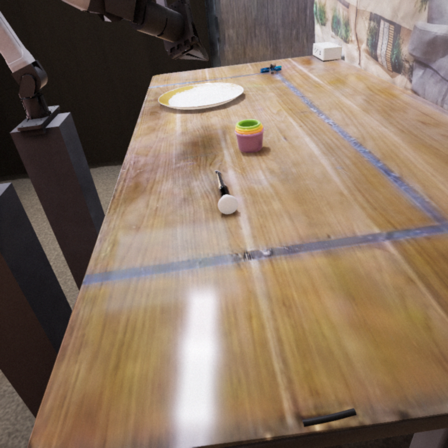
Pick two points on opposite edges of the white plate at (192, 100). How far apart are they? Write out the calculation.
True size ≈ 25.9 cm
Edges: (158, 100), (243, 91)
Size in pixels = √((243 - 158)² + (100 - 91)²) = 85 px
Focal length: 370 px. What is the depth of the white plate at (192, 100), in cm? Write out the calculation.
Distance = focal length × true size / size in pixels = 370 × 25.9 / 85 = 112.7 cm
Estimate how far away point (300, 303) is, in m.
0.402
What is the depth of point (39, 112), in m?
1.074
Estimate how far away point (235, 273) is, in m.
0.454
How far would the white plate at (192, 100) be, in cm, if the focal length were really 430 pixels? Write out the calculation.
Distance = focal length × true size / size in pixels = 430 × 25.9 / 85 = 131.0 cm
